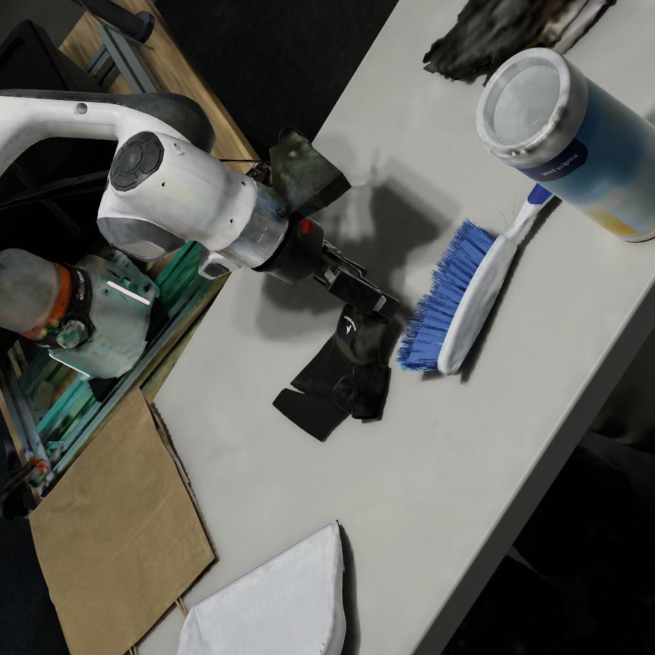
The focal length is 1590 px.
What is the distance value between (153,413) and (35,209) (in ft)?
1.676

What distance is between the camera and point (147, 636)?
6.239 ft

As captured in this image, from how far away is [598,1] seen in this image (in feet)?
5.616

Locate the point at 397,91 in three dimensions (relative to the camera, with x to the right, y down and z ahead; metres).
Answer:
(0.085, -0.286, 1.925)

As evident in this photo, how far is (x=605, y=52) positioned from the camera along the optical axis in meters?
1.698

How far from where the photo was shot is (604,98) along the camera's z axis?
146.2cm

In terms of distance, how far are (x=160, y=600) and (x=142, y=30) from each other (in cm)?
113.4

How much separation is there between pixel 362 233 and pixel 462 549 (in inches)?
17.57

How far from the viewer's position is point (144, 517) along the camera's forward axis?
6.464ft

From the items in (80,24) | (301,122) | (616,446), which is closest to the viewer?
(616,446)

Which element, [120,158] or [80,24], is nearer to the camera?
[120,158]

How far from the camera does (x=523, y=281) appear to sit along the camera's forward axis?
65.57 inches

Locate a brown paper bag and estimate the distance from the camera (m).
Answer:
[139, 497], 1.994 m

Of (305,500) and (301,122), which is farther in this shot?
(301,122)

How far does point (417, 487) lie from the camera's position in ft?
5.479

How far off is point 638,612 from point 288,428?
0.674 m

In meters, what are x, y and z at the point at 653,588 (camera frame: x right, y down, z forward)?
(0.456, 0.364, 2.222)

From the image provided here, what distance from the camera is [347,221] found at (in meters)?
1.906
